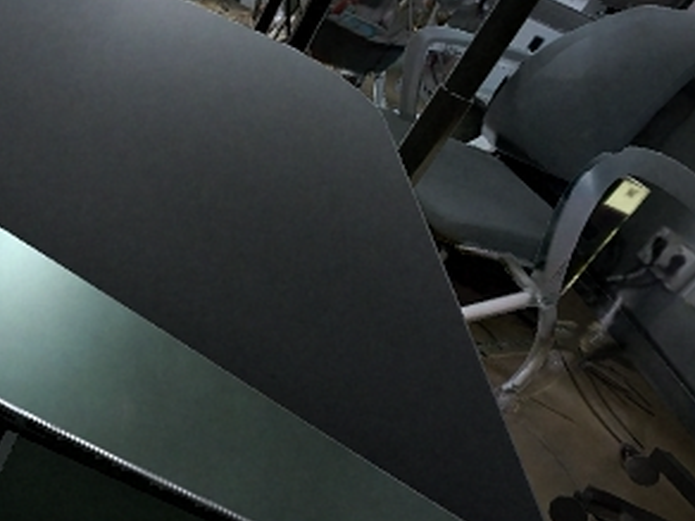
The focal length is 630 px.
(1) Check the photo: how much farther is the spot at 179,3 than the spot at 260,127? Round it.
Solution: About 0.08 m.
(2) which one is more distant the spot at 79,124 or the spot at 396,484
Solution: The spot at 79,124.
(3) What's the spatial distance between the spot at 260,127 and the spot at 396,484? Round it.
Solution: About 0.15 m.
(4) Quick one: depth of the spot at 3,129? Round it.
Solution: About 0.12 m.
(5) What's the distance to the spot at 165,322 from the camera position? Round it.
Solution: About 0.11 m.
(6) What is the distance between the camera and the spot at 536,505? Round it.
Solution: About 0.13 m.
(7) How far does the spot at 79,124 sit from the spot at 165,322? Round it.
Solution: About 0.07 m.
